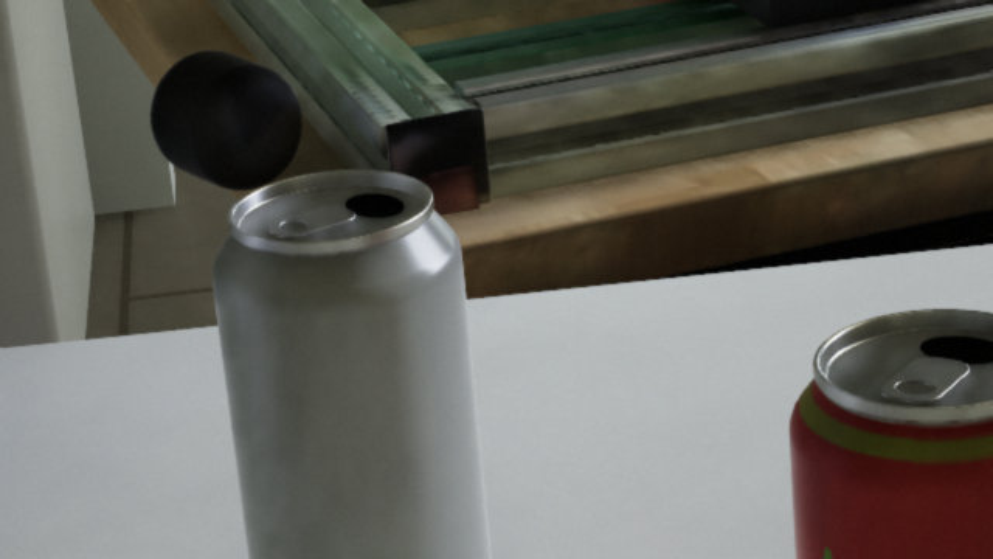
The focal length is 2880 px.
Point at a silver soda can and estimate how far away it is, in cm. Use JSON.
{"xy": [320, 329], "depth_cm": 72.9}
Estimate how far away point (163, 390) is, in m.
0.956
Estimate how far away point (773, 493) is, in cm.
84.8
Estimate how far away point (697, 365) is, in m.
0.938
